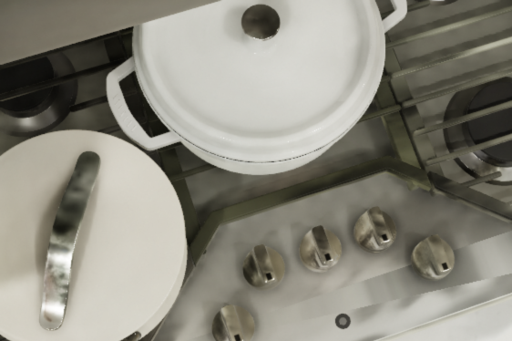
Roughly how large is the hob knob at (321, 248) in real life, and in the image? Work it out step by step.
Real size ≈ 4.5 cm
Edge pixels: (305, 265), (335, 235)
Size in the image = √((335 - 305)² + (265 - 235)²) = 42 px
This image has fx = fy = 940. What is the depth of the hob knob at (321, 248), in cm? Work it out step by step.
Distance = focal length × real size / size in the image = 940 × 4.5 / 42 = 100.7 cm
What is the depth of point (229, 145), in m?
0.862
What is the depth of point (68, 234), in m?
0.810
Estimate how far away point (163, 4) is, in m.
0.225
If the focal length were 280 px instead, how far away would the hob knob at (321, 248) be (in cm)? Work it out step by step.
Distance = focal length × real size / size in the image = 280 × 4.5 / 42 = 30.0 cm
